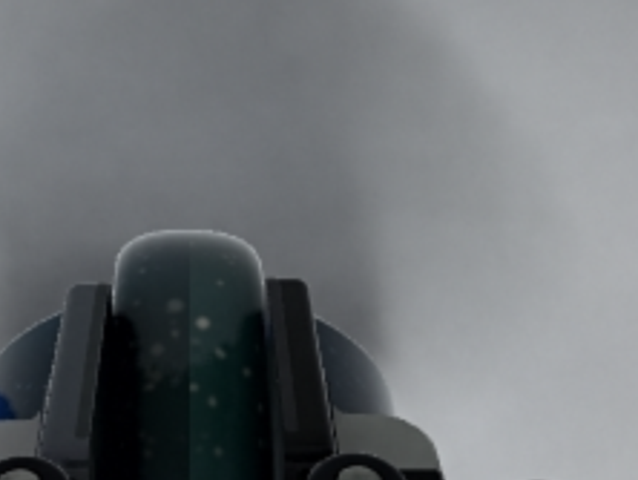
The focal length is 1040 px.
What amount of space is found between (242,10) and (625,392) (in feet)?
0.465

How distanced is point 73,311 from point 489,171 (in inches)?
4.31

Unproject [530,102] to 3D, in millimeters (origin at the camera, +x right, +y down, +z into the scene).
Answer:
(42, -27, 214)

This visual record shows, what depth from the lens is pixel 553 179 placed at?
22.7 cm

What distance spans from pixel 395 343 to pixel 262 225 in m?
0.048

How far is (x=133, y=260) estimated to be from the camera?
0.537ft

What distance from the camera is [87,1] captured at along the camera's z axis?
190 mm

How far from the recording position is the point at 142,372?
146 millimetres

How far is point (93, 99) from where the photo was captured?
0.664 ft

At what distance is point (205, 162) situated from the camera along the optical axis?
214 millimetres

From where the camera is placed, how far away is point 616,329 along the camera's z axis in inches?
10.05

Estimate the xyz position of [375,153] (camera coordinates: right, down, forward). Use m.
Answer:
(0.011, -0.018, 0.218)

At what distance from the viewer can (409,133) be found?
0.216 metres

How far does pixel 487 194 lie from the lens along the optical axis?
227 millimetres

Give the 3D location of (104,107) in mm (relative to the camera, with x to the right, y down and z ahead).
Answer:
(-43, -26, 204)
